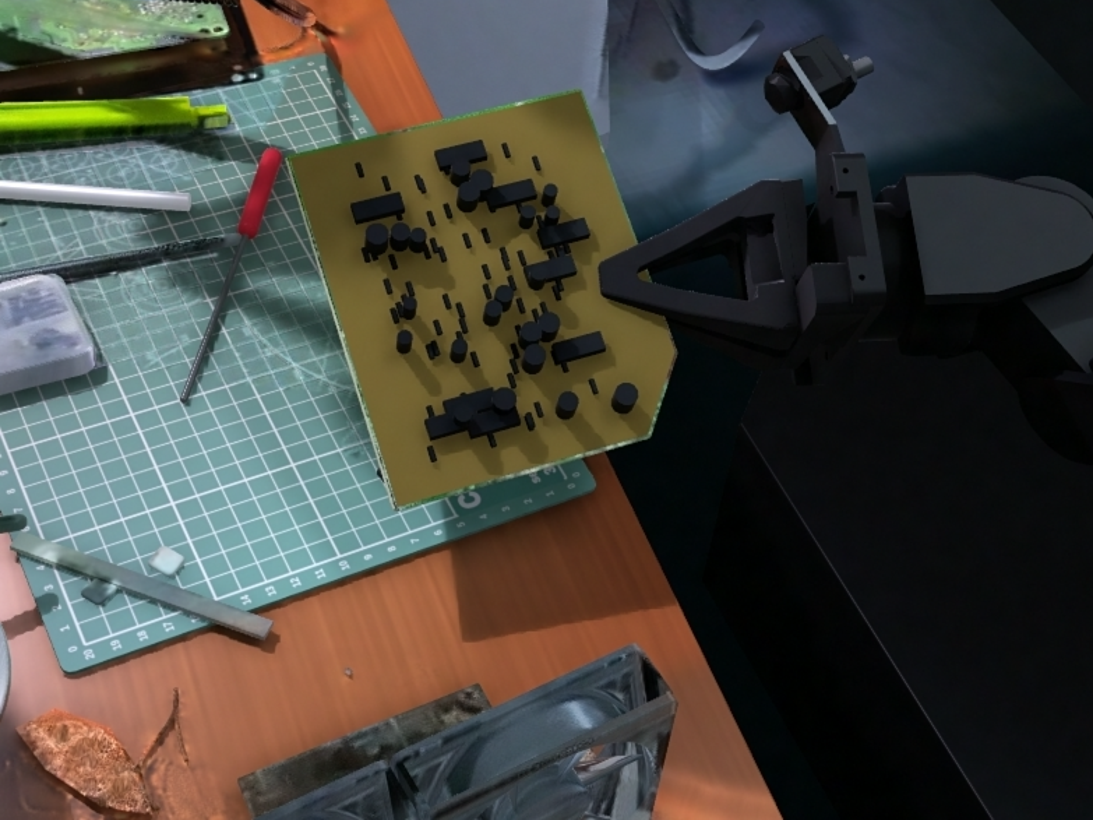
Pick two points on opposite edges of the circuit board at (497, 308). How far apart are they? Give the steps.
Real size ≈ 15.1 cm
Edge pixels: (439, 120), (546, 467)
Size in pixels = √((546 − 439)² + (467 − 120)²) = 363 px
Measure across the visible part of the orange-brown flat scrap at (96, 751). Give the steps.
Real size ≈ 2.4 cm
Edge pixels: (72, 787), (111, 730)
Size in pixels = √((111 − 72)² + (787 − 730)²) = 69 px
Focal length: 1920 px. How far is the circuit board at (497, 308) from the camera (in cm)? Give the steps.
Depth = focal length × real size ÷ size in pixels = 1920 × 15.1 ÷ 363 = 79.9 cm
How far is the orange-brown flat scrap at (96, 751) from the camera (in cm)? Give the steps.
Depth = focal length × real size ÷ size in pixels = 1920 × 2.4 ÷ 69 = 66.8 cm
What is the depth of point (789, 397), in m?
1.52
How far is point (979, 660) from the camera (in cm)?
137.3
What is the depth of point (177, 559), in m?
0.73
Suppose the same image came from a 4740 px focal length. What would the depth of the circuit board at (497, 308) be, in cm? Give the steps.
Depth = focal length × real size ÷ size in pixels = 4740 × 15.1 ÷ 363 = 197.2 cm
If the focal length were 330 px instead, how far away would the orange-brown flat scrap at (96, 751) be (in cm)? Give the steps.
Depth = focal length × real size ÷ size in pixels = 330 × 2.4 ÷ 69 = 11.5 cm
